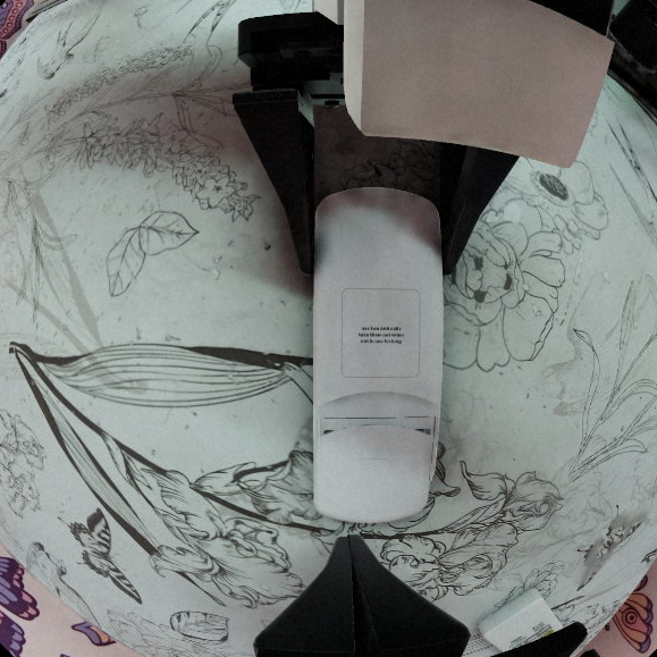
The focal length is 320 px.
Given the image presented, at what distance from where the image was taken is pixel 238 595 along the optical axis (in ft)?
0.496

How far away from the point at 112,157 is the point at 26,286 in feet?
0.379

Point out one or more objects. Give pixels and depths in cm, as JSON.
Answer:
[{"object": "white remote control", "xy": [371, 255], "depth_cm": 12.9}]

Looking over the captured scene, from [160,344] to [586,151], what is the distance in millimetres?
298

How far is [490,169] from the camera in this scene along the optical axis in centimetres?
9.2

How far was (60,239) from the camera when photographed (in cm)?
15.6

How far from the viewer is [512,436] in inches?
5.73

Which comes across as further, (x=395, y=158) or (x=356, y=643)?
(x=395, y=158)

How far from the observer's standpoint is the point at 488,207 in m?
0.146

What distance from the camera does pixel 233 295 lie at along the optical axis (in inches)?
5.94

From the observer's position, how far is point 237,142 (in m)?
0.151

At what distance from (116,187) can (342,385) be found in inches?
7.08

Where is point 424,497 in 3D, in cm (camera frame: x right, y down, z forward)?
(4.5, 7.9, 12.9)

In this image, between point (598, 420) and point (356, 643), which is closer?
point (356, 643)

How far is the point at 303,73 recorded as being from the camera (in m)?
0.110

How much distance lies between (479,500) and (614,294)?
15.3cm

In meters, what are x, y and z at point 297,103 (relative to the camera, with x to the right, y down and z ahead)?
(-0.009, -0.068, 0.079)

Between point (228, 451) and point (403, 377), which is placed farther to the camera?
point (228, 451)
